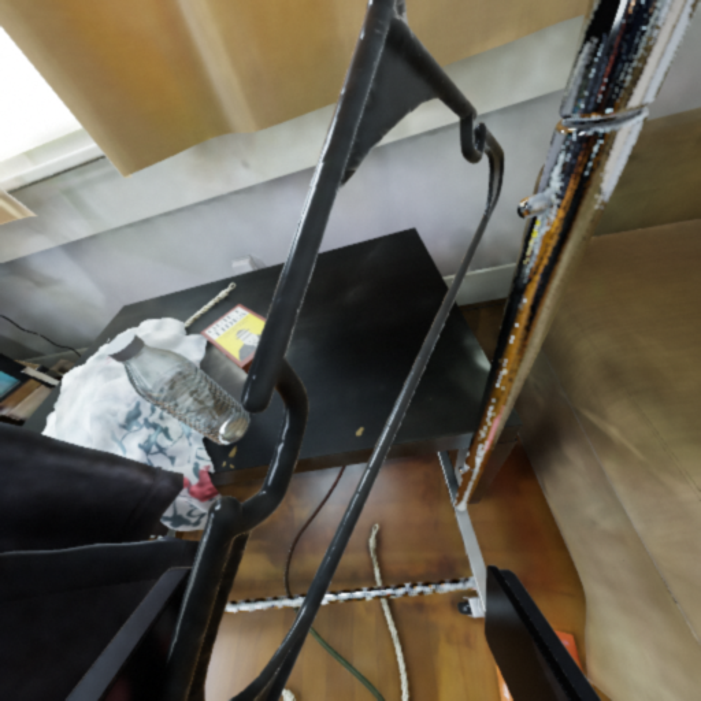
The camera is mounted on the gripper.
does the rope at column 400, row 656 sit closer to the lens than the black hanger at column 386, row 67 does
Write 1 for yes and 0 for no.
Answer:
0
Could you estimate how far the water bottle at column 166, row 367 is from the camera (inches)?
Answer:
Its depth is about 10.7 inches.
Distance of the clothes rack at column 633, row 36 from the lens (inches)?
Answer:
2.6 inches from the camera.
Seen from the camera, which is farther off, the spot at pixel column 603, row 303 or the spot at pixel column 562, row 145?
Answer:
the spot at pixel column 603, row 303
What distance separates the spot at pixel column 618, row 164 from the camera (inches)?
Answer:
Roughly 3.3 inches from the viewpoint.
Distance of the spot at pixel column 334, row 499 from camera < 50 inches? Write 1 for yes and 0 for no.
Answer:
1
In this picture, how far from the camera is the spot at pixel column 10, row 541 (inches)?
Answer:
It's 4.3 inches away.
